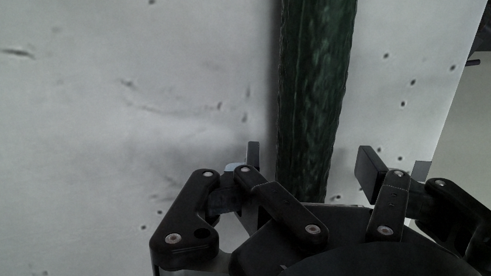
* **the spot at pixel x=16, y=246 offset from the fingertips along pointing direction:** 17 mm
* **the spot at pixel x=44, y=40 offset from the fingertips along pointing direction:** 18 mm
* **the spot at pixel x=44, y=40 offset left or right of the jaws:** left by 167 mm
* **planar TCP move to the spot at pixel x=16, y=246:** left by 242 mm, down by 96 mm
* **the spot at pixel x=44, y=40 vertical displacement from gripper boresight, wrist camera:** up by 70 mm
